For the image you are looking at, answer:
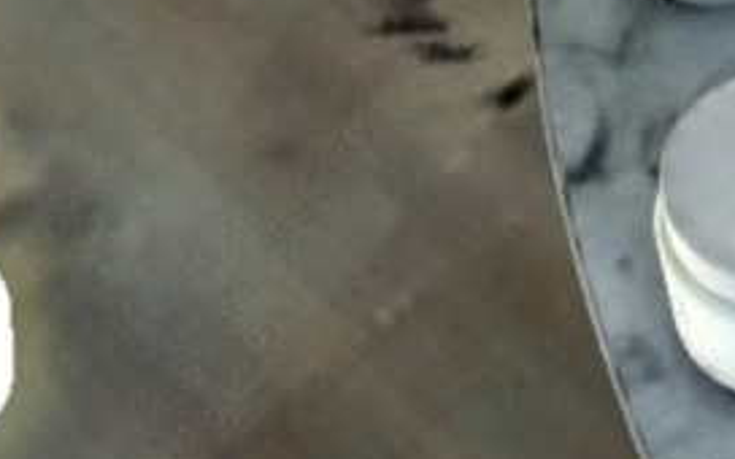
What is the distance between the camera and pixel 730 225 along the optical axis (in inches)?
10.19

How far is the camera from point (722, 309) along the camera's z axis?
27.7 cm

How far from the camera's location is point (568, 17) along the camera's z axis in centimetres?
39.2

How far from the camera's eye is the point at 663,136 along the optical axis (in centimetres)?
37.2

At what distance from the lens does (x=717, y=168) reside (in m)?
0.263

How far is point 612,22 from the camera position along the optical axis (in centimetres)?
38.7

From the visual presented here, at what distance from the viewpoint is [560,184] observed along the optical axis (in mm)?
376

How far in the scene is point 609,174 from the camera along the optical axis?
0.373 metres
